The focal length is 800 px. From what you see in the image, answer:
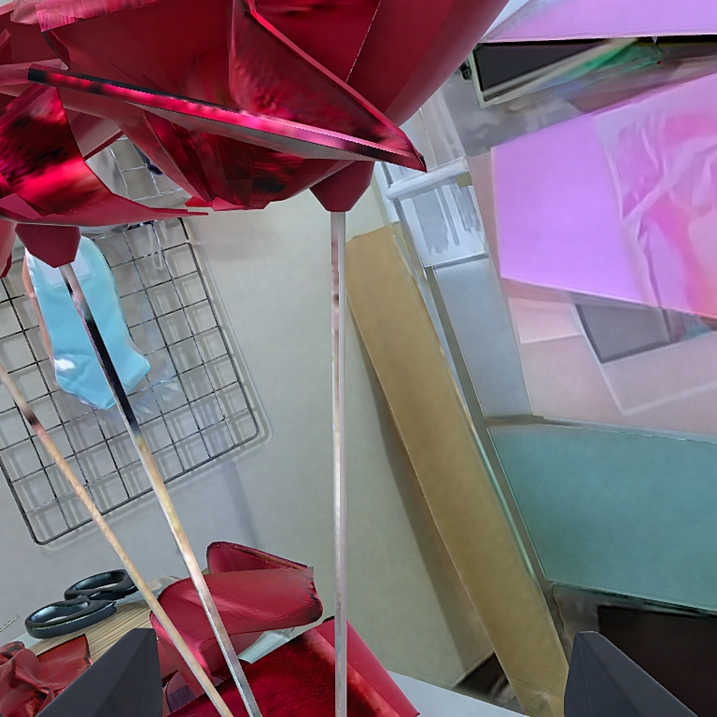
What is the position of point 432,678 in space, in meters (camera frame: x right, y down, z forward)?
(0.127, 0.547, 1.374)

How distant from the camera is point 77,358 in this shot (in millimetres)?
1001

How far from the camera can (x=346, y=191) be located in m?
0.12

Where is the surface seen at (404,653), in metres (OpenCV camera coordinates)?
(0.077, 0.493, 1.344)

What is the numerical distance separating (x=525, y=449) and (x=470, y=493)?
124mm

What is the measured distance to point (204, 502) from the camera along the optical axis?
1160mm

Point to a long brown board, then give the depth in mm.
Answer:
(379, 294), 1244 mm

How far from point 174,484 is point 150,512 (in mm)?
50

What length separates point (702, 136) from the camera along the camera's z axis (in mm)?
889

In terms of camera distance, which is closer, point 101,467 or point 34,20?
point 34,20

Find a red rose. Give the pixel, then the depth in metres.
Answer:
[154,66], 0.098 metres

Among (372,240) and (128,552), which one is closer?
(128,552)

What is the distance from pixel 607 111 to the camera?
3.173 ft

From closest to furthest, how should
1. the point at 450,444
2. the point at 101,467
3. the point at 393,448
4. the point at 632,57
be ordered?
1. the point at 632,57
2. the point at 101,467
3. the point at 450,444
4. the point at 393,448

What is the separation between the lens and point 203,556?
115.2 centimetres

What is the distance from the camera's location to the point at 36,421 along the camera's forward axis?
213 millimetres

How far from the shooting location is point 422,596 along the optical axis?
137.3cm

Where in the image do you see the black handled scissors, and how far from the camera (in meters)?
[102,603], 0.492 meters

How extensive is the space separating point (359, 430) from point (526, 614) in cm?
40.3

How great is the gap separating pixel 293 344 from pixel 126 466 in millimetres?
328
